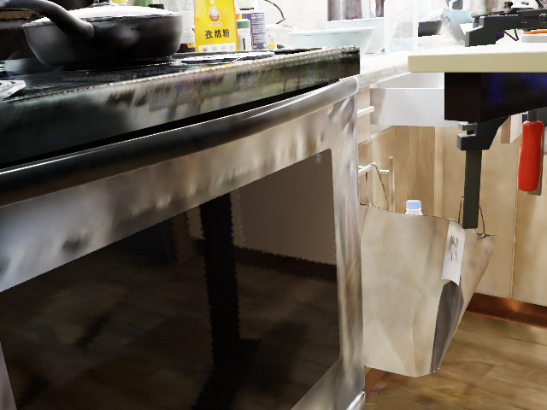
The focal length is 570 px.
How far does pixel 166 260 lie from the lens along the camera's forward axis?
0.616m

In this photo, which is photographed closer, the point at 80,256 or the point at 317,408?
the point at 80,256

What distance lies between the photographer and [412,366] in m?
1.112

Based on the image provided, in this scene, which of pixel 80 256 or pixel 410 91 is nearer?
pixel 80 256

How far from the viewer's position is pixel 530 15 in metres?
0.601

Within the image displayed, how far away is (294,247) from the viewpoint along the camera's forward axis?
32.86 inches

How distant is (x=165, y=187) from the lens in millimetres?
604

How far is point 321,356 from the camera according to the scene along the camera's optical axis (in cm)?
94.7

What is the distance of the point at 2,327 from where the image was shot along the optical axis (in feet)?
1.529

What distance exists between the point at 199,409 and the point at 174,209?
0.835 feet

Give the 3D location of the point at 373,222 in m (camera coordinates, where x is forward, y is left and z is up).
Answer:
(1.203, -0.211, -0.037)

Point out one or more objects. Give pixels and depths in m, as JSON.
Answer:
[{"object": "small spice jar", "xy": [246, 37], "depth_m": 1.321}, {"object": "glass lid", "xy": [103, 6], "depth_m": 0.944}, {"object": "black frying pan", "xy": [123, 45], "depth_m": 0.880}, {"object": "brown paper bag", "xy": [415, 278], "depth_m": 1.164}]

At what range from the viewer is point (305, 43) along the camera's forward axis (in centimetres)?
115.4

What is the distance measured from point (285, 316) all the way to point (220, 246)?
0.203 metres

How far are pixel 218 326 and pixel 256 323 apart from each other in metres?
0.084

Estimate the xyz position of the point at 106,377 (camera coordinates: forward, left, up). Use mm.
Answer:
(564, 165, -170)

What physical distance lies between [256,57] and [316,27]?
138.7 cm

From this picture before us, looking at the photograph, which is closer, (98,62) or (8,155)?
(8,155)
